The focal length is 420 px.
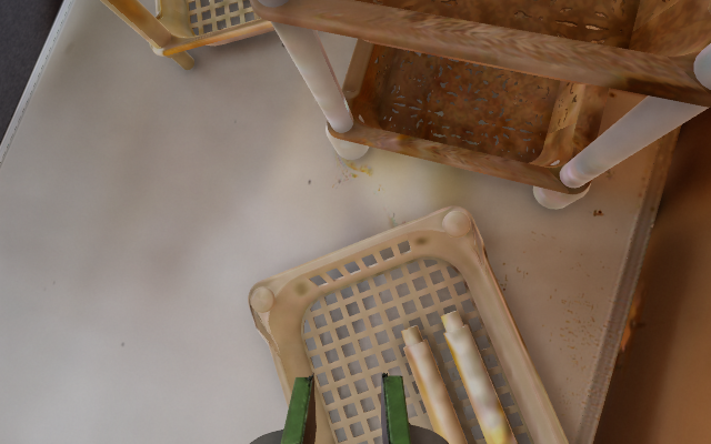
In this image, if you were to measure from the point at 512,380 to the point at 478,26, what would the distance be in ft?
0.809

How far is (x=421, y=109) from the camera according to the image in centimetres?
35.0

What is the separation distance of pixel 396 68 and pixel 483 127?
3.58 inches

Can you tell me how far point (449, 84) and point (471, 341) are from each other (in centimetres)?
20.7

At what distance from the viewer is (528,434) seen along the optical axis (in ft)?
0.980

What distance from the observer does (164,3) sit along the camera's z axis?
390 mm

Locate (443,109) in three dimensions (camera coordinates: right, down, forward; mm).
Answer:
(73, -94, 346)

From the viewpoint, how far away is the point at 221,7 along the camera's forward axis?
1.324ft

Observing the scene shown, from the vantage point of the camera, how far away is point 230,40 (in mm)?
389

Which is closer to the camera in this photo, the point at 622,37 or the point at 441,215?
the point at 622,37

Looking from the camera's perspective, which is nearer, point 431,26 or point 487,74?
point 431,26

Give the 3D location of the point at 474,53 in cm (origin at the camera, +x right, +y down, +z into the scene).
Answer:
(4.4, -6.3, 15.5)

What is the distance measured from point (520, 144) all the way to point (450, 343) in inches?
6.47

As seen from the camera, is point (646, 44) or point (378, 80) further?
point (378, 80)

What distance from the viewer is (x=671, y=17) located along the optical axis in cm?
17.2

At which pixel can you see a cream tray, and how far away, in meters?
(287, 315), 0.324 meters

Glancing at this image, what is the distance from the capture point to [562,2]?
201mm

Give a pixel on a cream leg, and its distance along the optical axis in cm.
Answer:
(442, 419), 29.2 cm

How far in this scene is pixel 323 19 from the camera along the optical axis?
16.6 cm
